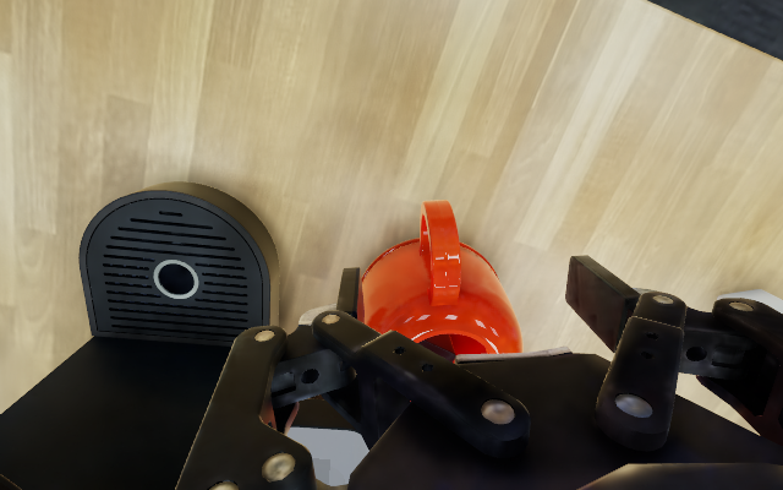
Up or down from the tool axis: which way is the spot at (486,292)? down
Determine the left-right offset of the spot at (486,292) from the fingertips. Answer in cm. right 2.5
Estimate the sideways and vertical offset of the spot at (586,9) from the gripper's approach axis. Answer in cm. right 9.0, then up 12.3
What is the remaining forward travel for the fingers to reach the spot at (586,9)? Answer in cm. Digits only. 10.3
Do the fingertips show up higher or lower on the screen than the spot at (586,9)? lower
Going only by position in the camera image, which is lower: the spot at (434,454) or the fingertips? the spot at (434,454)
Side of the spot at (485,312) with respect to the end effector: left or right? right
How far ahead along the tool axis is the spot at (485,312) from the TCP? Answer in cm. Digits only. 2.4
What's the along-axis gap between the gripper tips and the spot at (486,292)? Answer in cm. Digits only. 3.6
